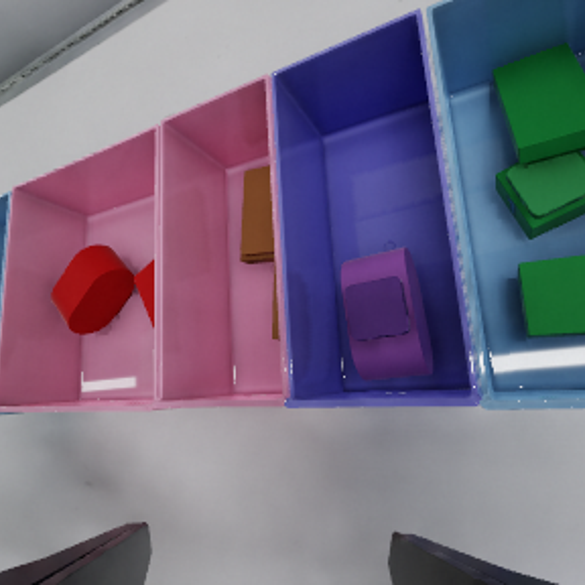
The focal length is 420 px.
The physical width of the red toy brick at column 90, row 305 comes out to 0.060 m.
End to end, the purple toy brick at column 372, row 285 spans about 0.060 m.
